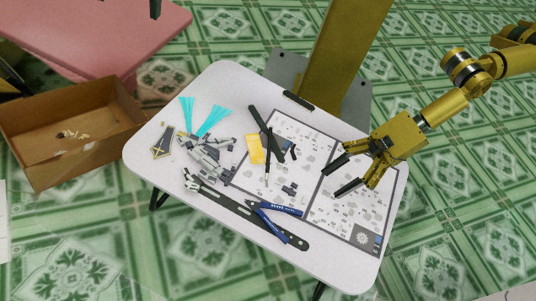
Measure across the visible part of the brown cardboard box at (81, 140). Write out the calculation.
True span ≈ 23.6 cm
Edge pixels: (60, 89), (93, 169)
Span in the image = sqrt((93 - 60)^2 + (169 - 89)^2) = 87 px
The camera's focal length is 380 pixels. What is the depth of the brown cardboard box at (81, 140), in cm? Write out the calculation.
Distance from the camera = focal length * true span / span in the image = 380 * 23.6 / 87 = 103.1 cm
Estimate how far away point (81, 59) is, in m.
1.212
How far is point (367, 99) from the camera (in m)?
1.544
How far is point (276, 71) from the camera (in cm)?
147.6
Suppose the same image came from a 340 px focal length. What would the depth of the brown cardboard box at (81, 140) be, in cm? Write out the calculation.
Distance from the camera = focal length * true span / span in the image = 340 * 23.6 / 87 = 92.2 cm
